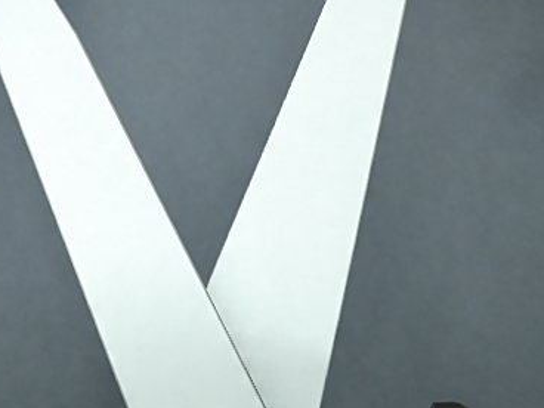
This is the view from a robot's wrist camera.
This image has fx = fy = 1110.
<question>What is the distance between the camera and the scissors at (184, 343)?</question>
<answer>~11.3 centimeters.</answer>
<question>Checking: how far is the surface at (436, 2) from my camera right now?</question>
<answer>~19.7 centimeters.</answer>
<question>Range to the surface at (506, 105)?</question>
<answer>~19.6 centimeters.</answer>
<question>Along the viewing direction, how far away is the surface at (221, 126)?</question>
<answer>~19.3 centimeters.</answer>
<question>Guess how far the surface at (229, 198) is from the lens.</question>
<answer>~19.2 centimeters.</answer>
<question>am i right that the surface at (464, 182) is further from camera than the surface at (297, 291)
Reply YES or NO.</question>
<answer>YES.</answer>
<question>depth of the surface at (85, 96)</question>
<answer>~11.6 centimeters.</answer>
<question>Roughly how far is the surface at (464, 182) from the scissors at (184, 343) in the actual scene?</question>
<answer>~9.3 centimeters.</answer>
